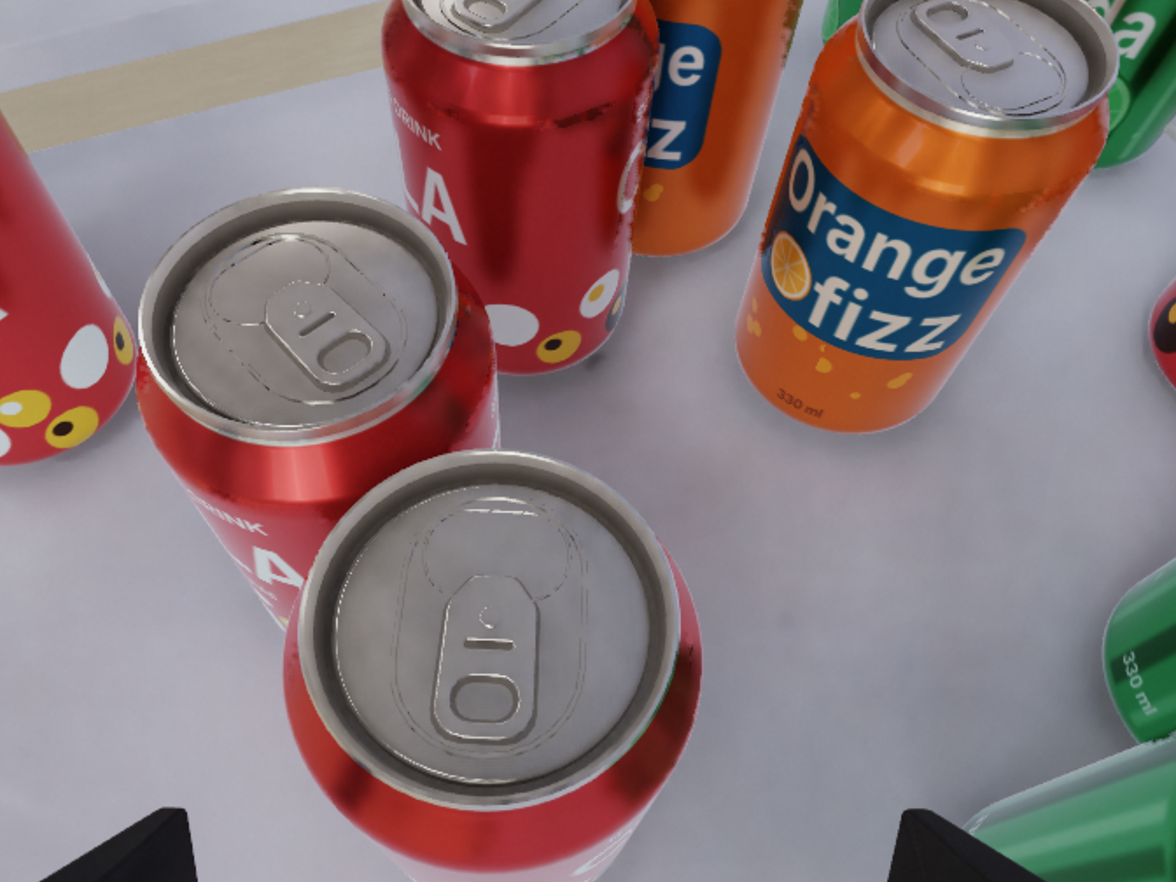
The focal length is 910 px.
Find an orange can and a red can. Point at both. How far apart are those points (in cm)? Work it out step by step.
Orange can: at (861, 254), depth ≈ 21.3 cm
Red can: at (490, 616), depth ≈ 13.1 cm
Offset in the image plane ≈ 11.0 cm
Depth offset = 21.3 - 13.1 = 8.2 cm
Total distance = sqrt(offset in the image plane^2 + depth offset^2) = sqrt(11.0^2 + 8.2^2) = 13.7 cm
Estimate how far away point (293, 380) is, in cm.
15.3
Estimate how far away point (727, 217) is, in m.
0.299
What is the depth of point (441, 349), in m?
0.151
